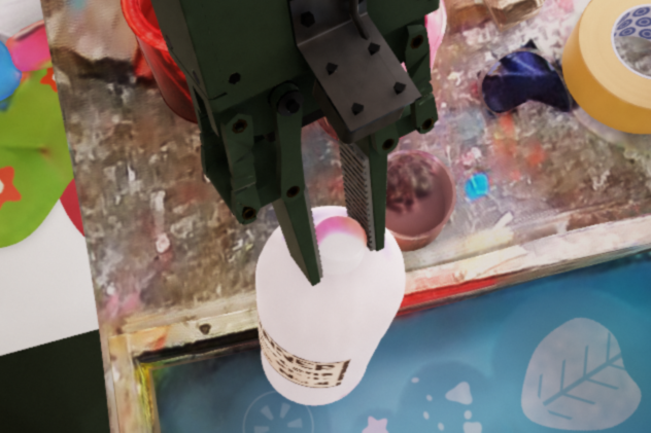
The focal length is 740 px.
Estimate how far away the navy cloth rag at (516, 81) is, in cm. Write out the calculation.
Actual size ≈ 7.6 cm
Opposite edges: (482, 82), (562, 81)
Size in the image = √((562 − 482)² + (82 − 81)²) = 80 px
Distance from the camera = focal length × actual size ÷ size in the image = 740 × 7.6 ÷ 80 = 70.3 cm
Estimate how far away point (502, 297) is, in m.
0.646
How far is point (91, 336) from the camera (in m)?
0.953
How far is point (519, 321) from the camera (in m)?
0.638
